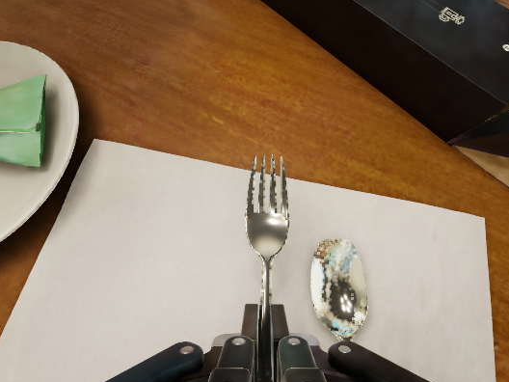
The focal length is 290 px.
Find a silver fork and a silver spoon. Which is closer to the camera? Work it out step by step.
Silver fork: at (272, 233), depth ~ 17.6 cm
Silver spoon: at (341, 305), depth ~ 21.9 cm
Compare the depths: 17.6 < 21.9
Closer to the camera: silver fork
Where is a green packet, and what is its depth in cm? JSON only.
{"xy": [20, 137], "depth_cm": 25.1}
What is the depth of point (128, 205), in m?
0.253
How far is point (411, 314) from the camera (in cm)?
21.9
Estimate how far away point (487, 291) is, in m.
0.224
